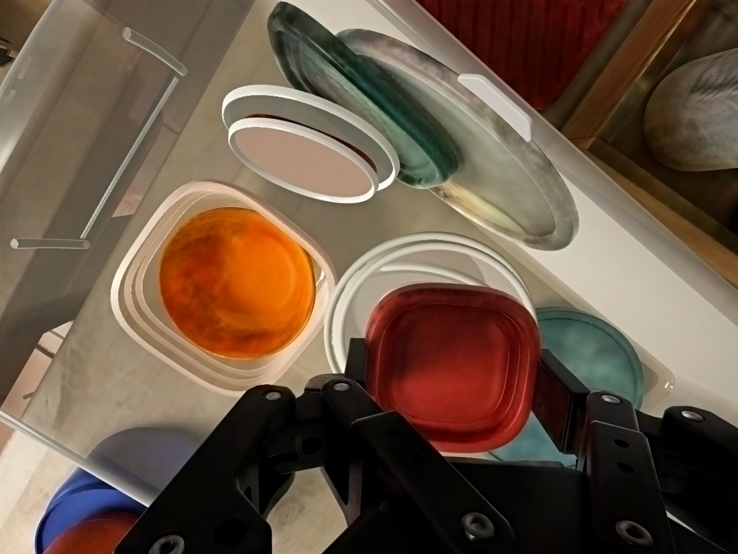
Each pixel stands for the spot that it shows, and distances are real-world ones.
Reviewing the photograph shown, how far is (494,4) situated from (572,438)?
0.674ft

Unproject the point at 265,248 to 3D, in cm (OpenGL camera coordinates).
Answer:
(-5.7, 1.6, -22.7)

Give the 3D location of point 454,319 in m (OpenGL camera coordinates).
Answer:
(0.032, -0.016, -0.155)

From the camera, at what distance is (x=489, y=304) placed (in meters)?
0.147

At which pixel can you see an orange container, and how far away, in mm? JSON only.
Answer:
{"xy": [202, 274], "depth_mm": 230}

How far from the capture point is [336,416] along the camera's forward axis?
0.106 meters

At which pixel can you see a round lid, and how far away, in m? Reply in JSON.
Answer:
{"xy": [345, 177], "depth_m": 0.197}

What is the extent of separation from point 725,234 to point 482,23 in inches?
6.06

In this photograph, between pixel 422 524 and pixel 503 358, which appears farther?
pixel 503 358

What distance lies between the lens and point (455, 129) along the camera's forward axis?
0.137 m

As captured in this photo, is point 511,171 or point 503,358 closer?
point 511,171

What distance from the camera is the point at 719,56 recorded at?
0.184m

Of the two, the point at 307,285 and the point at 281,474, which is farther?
the point at 307,285

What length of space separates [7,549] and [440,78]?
421mm

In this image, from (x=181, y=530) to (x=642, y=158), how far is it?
0.258m

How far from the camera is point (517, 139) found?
111mm

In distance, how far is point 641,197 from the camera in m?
0.196

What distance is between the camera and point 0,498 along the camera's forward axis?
28.8 centimetres

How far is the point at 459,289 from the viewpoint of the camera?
148mm
